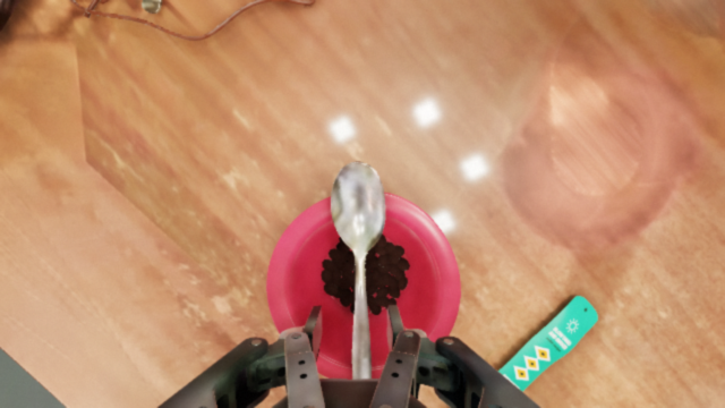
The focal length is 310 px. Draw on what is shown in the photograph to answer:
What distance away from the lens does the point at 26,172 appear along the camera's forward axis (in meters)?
0.281

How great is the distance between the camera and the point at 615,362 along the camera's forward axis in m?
0.294

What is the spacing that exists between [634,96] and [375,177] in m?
0.251

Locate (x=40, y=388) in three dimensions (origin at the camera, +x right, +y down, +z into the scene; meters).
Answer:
(-1.151, 0.657, 1.100)

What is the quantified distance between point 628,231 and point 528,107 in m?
0.148

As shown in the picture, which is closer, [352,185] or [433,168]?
[352,185]

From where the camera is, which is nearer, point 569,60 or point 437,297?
point 437,297

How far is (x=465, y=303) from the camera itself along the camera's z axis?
0.949ft

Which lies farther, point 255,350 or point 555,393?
point 555,393

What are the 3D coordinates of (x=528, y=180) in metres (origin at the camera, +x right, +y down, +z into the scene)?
(0.150, -0.021, 0.279)

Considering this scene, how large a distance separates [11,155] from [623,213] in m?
0.558

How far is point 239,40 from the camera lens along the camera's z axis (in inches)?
10.61

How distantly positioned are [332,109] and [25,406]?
5.440ft

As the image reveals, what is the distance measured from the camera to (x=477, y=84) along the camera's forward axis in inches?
10.70

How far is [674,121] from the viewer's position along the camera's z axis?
27.4 centimetres

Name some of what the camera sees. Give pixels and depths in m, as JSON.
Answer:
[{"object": "green packet", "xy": [537, 357], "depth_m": 0.281}, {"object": "silver spoon", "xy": [366, 193], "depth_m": 0.226}]

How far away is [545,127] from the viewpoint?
0.275m

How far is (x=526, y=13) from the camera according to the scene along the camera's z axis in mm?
266
